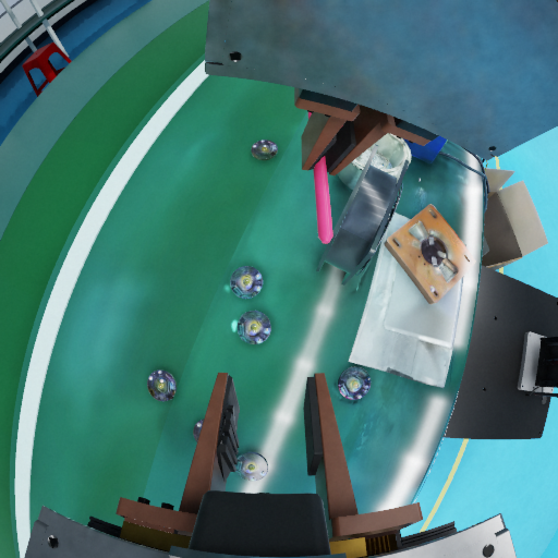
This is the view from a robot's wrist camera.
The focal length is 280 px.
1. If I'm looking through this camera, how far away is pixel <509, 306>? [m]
It's roughly 0.593 m from the lens.
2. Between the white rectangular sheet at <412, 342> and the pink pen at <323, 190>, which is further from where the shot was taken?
The white rectangular sheet is the more distant one.
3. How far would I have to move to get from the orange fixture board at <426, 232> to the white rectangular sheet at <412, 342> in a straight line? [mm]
Just about 150 mm.
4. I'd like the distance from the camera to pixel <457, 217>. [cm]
36.0 cm.
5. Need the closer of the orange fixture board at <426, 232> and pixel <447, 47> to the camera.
The nearer one is pixel <447, 47>.
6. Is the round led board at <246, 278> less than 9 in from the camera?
no
